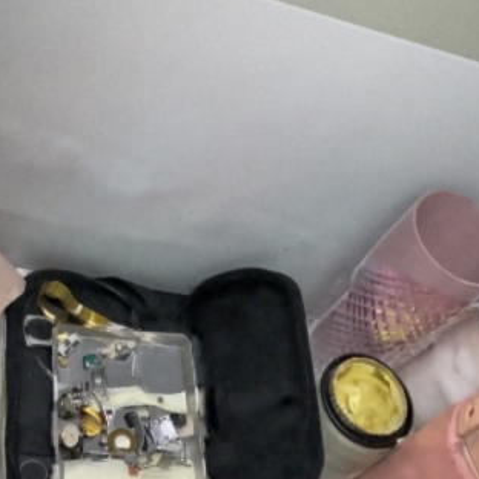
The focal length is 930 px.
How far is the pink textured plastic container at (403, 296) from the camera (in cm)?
66.8
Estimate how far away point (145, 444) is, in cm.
66.3
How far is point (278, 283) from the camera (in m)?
0.70
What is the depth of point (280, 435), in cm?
65.6
